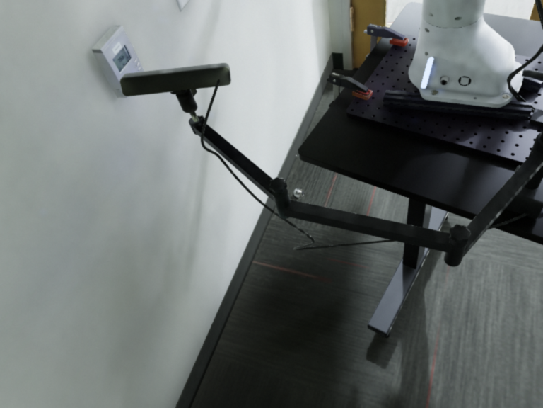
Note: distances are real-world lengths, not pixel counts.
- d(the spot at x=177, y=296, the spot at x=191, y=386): 0.4 metres.
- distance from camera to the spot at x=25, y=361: 0.8 metres.
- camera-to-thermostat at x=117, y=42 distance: 0.9 metres.
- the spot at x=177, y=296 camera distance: 1.3 metres.
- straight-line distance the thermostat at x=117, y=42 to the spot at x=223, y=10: 0.5 metres.
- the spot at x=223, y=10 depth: 1.3 metres.
